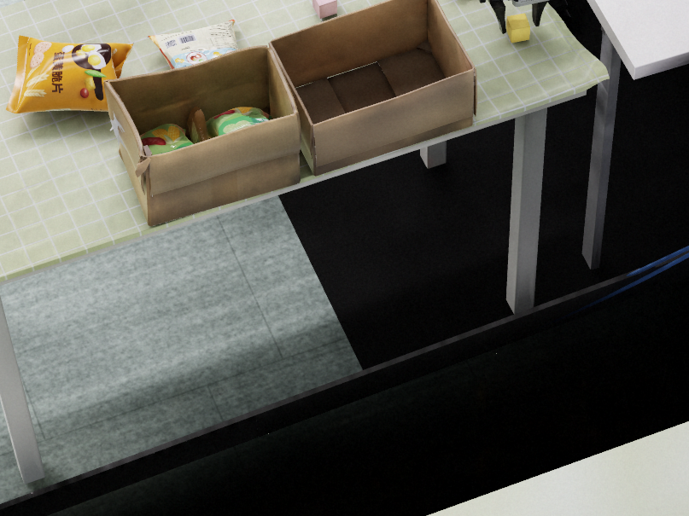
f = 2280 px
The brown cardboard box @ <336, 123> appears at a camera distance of 12.6 ft.
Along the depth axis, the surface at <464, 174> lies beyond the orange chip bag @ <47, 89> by 2.9 ft.
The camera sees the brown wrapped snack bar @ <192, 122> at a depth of 12.9 ft.
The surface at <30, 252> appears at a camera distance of 12.7 ft.
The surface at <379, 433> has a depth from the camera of 14.7 ft.
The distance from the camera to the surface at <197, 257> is 15.6 ft.
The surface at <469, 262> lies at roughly 15.5 ft from the camera.
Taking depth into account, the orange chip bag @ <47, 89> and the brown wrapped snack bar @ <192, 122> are 0.9 ft apart.
